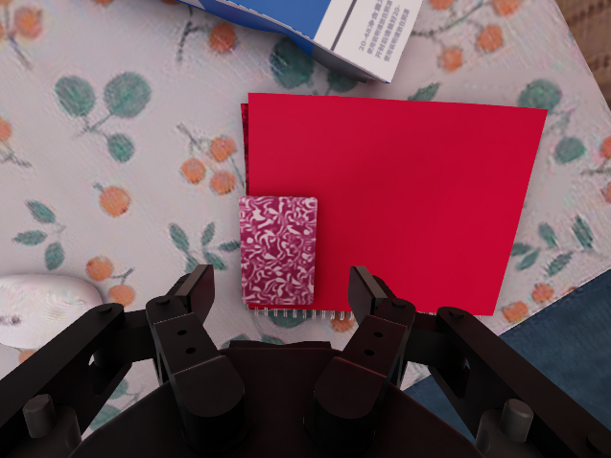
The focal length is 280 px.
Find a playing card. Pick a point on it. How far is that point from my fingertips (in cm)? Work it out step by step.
Where the fingertips would meet: pixel (281, 281), depth: about 15.3 cm
Playing card: pixel (272, 268), depth: about 22.0 cm
Ahead = object depth - fingertip depth = 22.0 - 15.3 = 6.7 cm
Right of the fingertips: about -0.7 cm
Down from the fingertips: about 0.2 cm
Straight-line distance = sqrt(ahead^2 + right^2 + down^2) = sqrt(6.7^2 + (-0.7)^2 + 0.2^2) = 6.7 cm
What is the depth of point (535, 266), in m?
0.245
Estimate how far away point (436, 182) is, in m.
0.212
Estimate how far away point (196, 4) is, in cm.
19.8
